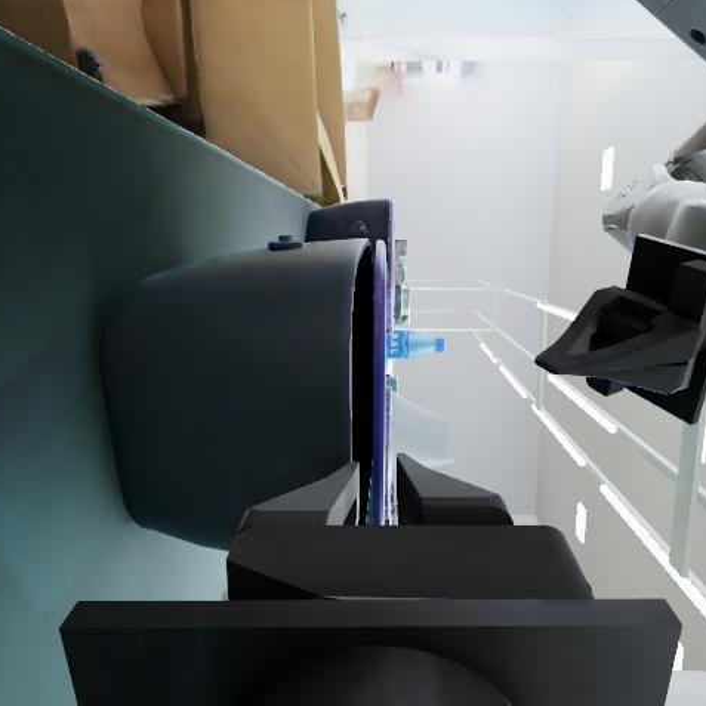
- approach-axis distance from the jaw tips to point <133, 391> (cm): 1.8
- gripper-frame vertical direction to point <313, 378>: up
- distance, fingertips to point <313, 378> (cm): 4.2
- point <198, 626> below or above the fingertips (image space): below
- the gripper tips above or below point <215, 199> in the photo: below
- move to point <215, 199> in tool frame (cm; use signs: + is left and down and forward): +10.4, -8.9, +17.7
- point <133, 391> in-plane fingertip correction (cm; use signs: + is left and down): +9.3, -2.4
